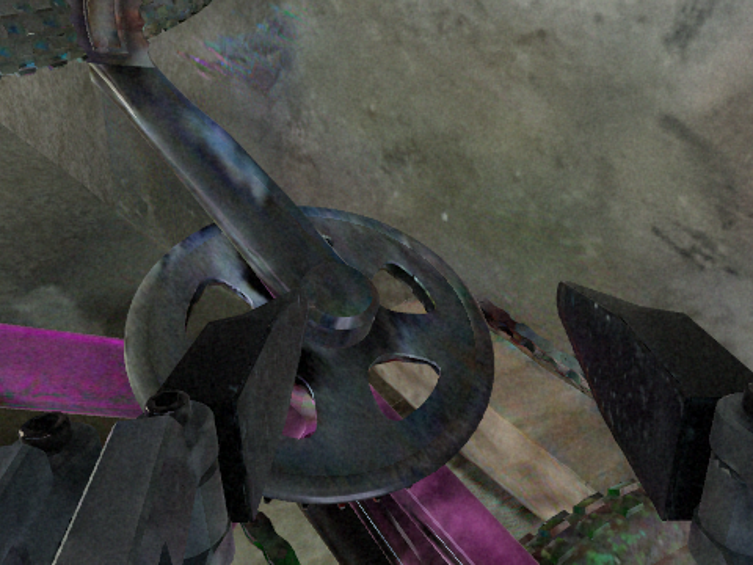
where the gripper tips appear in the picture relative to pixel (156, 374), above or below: above
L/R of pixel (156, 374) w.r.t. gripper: left
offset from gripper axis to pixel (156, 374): left 9.6 centimetres; down 5.6 centimetres
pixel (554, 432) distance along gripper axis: 26.9 centimetres
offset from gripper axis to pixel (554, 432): right 12.4 centimetres; down 23.4 centimetres
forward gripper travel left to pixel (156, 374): 5.5 centimetres
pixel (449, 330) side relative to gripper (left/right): right
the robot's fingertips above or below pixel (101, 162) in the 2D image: below
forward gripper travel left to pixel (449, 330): 10.2 centimetres
